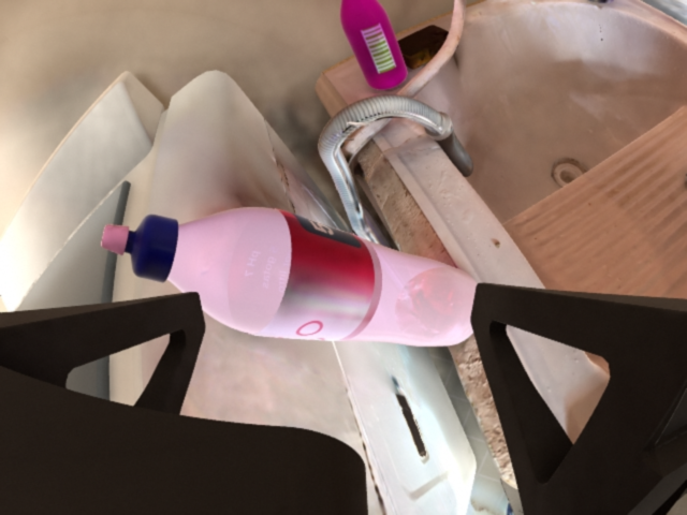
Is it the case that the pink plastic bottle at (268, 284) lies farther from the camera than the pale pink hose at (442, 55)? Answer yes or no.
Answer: no
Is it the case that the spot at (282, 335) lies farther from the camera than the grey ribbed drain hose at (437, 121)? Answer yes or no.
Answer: no
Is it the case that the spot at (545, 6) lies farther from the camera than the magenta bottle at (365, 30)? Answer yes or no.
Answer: yes
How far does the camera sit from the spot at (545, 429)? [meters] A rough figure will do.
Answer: Its depth is about 0.07 meters.
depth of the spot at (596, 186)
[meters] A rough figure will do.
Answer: The spot at (596, 186) sits about 0.34 meters away.
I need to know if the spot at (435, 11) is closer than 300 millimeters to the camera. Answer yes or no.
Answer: no
